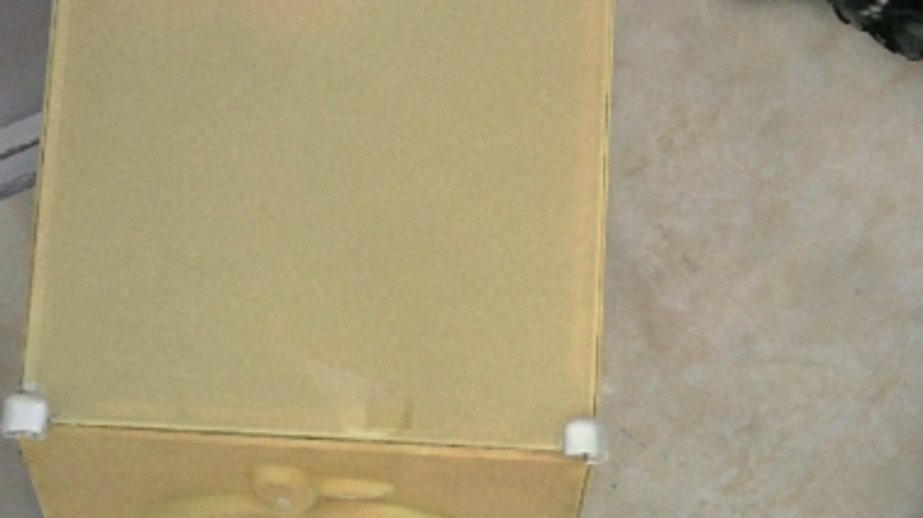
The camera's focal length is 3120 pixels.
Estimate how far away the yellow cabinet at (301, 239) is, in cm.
193.0
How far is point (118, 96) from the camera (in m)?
1.956
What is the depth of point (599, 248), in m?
1.943
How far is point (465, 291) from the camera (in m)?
1.930
